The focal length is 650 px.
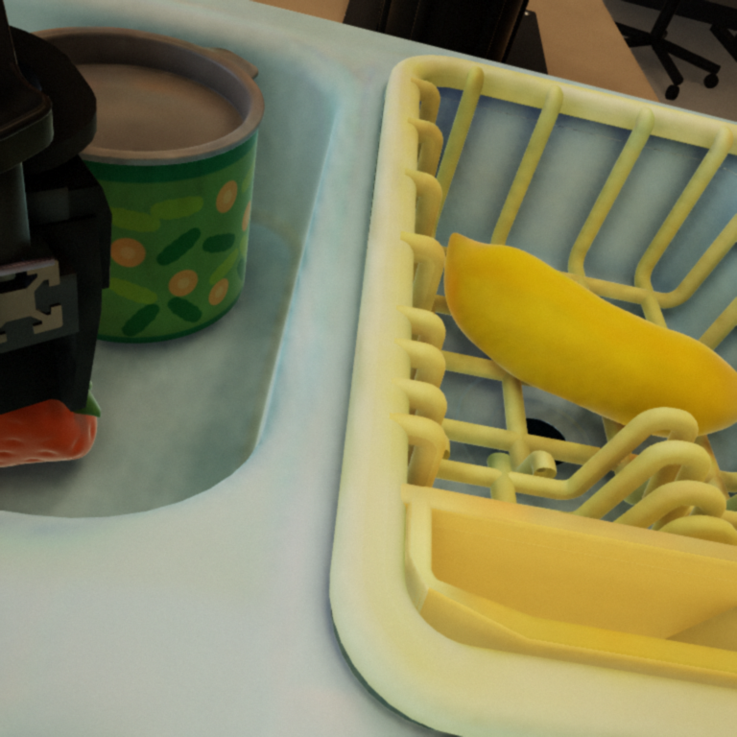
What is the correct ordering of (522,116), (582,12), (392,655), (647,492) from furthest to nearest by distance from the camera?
1. (582,12)
2. (522,116)
3. (647,492)
4. (392,655)

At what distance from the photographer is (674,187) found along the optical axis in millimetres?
214

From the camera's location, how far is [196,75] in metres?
0.18

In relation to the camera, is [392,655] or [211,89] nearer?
[392,655]

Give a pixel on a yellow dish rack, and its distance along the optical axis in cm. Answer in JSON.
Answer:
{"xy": [435, 639], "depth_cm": 7.3}

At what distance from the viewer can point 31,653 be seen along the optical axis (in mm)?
70

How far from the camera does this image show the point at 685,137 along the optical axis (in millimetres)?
198

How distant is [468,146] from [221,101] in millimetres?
78

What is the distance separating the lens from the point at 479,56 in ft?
1.38

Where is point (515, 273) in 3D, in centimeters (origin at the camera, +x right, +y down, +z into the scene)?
(3.8, -2.4, 16.7)

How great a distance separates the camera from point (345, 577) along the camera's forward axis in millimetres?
76

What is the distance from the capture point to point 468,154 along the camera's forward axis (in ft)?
0.69

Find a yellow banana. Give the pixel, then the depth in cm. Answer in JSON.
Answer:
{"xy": [630, 366], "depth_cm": 15.5}

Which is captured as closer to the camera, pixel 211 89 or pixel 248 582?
pixel 248 582

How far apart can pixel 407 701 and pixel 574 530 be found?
1.26 inches

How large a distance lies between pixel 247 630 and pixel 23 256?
0.159ft

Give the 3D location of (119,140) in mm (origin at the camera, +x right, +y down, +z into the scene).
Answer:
(-59, -54, 155)

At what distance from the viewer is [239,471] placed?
0.09 m

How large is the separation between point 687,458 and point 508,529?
0.05 meters
